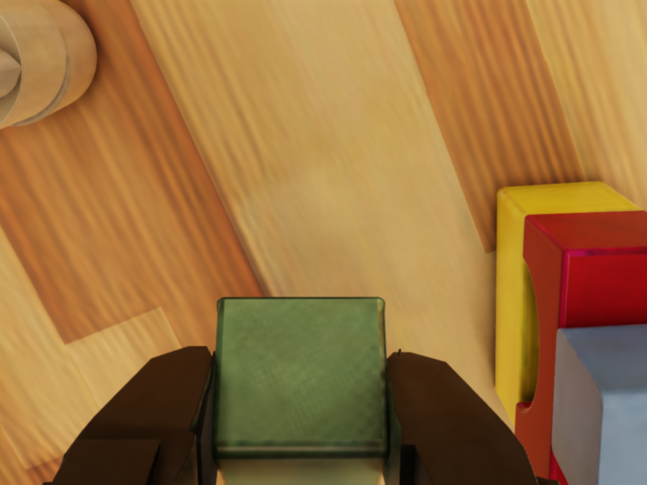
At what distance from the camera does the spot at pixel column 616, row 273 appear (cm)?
17.1
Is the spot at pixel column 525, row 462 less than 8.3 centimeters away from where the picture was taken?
no
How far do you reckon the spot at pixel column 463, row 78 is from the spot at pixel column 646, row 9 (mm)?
49
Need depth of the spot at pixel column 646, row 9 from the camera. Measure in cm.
21.3
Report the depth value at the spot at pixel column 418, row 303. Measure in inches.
9.3
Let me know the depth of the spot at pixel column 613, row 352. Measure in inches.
6.3
